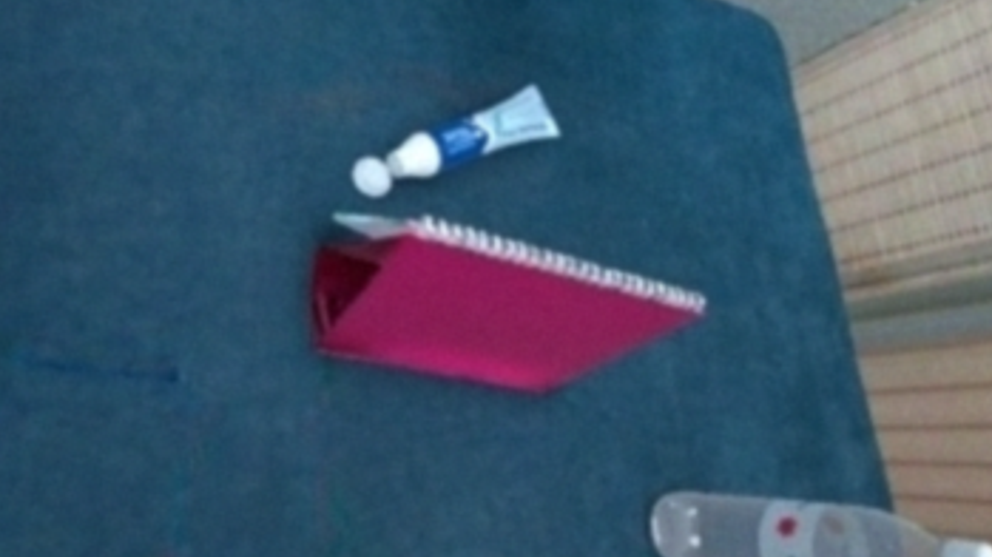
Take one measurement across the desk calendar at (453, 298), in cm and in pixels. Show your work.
Actual size ≈ 24.4 cm
Edges: (313, 273), (658, 335)
Size in pixels = √((658 - 313)² + (335 - 273)²) = 351 px
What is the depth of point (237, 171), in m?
0.442
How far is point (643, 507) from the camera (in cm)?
53.9
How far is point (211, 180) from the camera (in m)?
0.432
